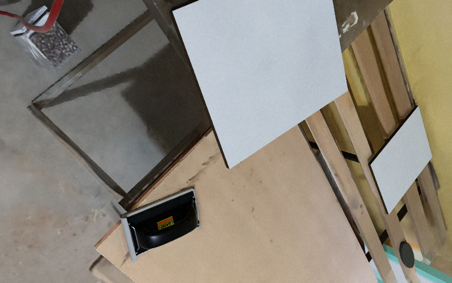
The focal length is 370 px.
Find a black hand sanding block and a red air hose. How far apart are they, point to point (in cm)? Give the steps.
Black hand sanding block: pixel (140, 230), depth: about 75.8 cm
Red air hose: pixel (52, 17), depth: about 51.2 cm
Offset across the image: about 36.2 cm
Depth offset = 75.8 - 51.2 = 24.6 cm
Total distance = sqrt(offset across the image^2 + depth offset^2) = sqrt(36.2^2 + 24.6^2) = 43.8 cm
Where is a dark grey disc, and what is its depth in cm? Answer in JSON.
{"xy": [408, 259], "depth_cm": 150.1}
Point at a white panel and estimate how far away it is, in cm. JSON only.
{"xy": [392, 177], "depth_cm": 130.5}
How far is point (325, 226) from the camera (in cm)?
116.8
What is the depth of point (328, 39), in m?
0.65
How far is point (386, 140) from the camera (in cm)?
125.5
